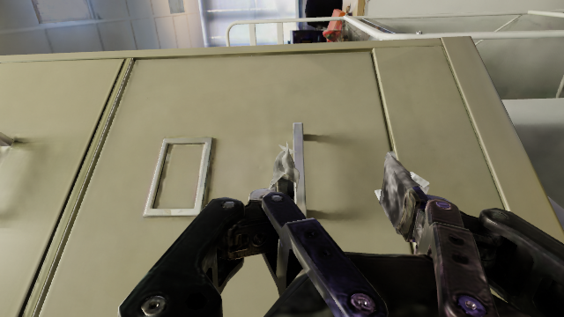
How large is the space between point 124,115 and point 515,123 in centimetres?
59.6

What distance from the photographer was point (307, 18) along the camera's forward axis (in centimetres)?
108.2

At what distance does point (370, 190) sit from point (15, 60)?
48.2cm

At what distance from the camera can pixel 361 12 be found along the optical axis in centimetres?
114.6

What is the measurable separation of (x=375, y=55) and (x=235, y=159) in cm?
21.6

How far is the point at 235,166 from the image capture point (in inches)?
12.47

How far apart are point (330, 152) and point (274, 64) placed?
0.480ft

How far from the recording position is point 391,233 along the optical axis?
27.3 centimetres

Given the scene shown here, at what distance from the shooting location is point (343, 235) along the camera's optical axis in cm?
27.4

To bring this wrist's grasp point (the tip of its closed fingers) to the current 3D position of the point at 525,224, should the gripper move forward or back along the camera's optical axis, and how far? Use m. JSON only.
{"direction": "back", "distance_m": 0.065}

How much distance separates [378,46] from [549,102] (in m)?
0.452

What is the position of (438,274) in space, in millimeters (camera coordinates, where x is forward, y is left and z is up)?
(86, -43, -32)

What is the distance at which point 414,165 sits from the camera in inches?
11.89

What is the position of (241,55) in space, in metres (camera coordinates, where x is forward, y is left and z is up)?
(0.405, 0.051, 0.133)

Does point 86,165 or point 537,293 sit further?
point 86,165

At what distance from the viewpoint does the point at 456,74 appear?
1.184 feet

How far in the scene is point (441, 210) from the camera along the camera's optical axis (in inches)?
4.78

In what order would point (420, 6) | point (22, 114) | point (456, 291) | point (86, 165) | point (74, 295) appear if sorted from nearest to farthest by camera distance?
point (456, 291) < point (74, 295) < point (86, 165) < point (22, 114) < point (420, 6)

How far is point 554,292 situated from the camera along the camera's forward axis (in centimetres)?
10.4

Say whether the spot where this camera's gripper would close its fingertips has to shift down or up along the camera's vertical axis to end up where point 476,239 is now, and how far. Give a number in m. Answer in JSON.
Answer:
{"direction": "down", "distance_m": 0.026}

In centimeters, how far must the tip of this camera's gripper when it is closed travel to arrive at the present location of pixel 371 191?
12.9

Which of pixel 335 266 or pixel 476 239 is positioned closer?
pixel 335 266

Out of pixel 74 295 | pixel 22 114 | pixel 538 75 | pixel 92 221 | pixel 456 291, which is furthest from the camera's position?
pixel 538 75

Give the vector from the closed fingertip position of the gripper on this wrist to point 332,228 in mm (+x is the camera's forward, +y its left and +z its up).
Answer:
(98, -14, -57)

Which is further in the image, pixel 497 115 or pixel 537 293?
pixel 497 115

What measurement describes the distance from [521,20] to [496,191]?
121.5 cm

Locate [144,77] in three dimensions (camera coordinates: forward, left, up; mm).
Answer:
(394, 171, 102)
